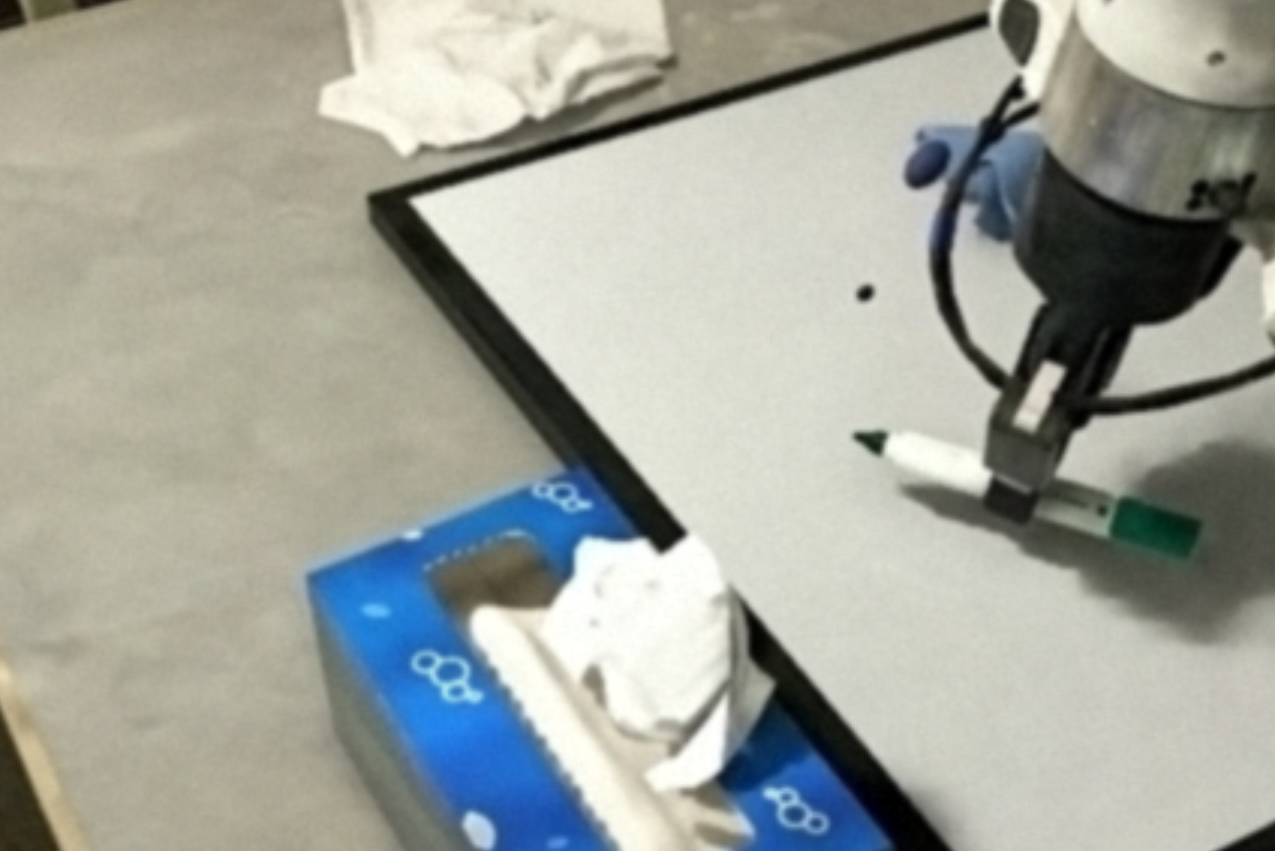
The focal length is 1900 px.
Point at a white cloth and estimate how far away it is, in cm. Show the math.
Pixel: (419, 37)
Edge pixels: (355, 69), (670, 50)
Span in pixels = sqrt((670 - 355)**2 + (69 - 50)**2) = 316 px
Actual span ~ 19.2 cm
Distance from the camera = focal length * actual span / span in pixels = 1900 * 19.2 / 316 = 115.4 cm
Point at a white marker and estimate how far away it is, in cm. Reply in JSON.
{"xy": [963, 470], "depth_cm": 82.0}
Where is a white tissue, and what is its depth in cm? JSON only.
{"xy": [681, 669], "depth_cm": 65.3}
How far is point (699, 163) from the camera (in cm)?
106.2
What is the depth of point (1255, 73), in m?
0.620
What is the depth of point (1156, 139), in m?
0.640
